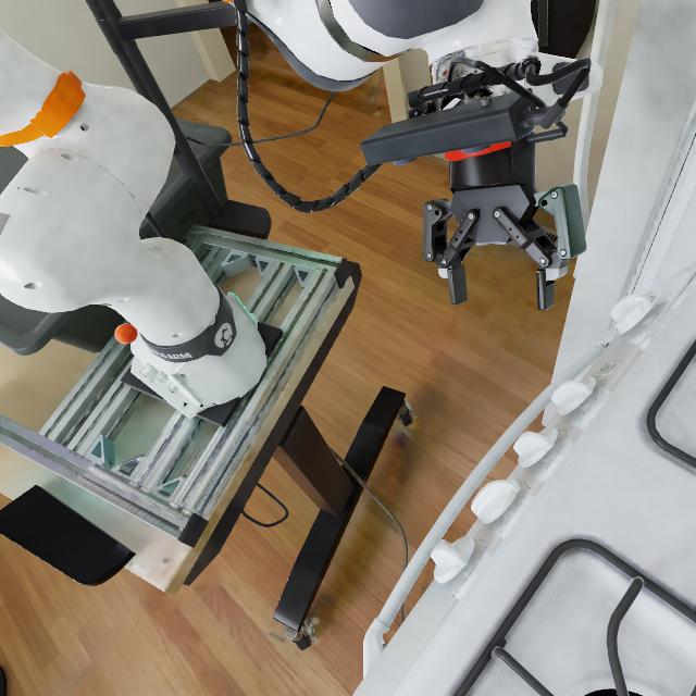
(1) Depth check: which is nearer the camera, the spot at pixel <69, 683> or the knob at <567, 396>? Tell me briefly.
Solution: That would be the knob at <567, 396>.
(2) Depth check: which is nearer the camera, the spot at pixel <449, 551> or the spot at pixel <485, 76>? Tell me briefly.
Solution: That would be the spot at pixel <485, 76>.
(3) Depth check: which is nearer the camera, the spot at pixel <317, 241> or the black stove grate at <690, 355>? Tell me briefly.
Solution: That would be the black stove grate at <690, 355>.
